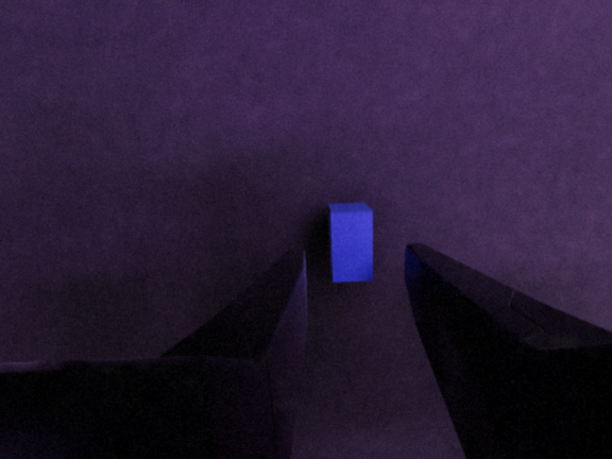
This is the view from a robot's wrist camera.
Point column 323, row 168 has a depth from the camera of 140 millimeters.
Between point column 456, row 407 and point column 262, row 196, the one that lies farther from the camera is point column 262, row 196.
Between point column 448, row 420 and point column 498, row 166, the one that lies farther from the camera is point column 448, row 420.
From the look of it, point column 398, row 309 is 151 millimeters from the camera.
A straight line from point column 448, row 420 to point column 323, row 168 would be 111 millimeters long.
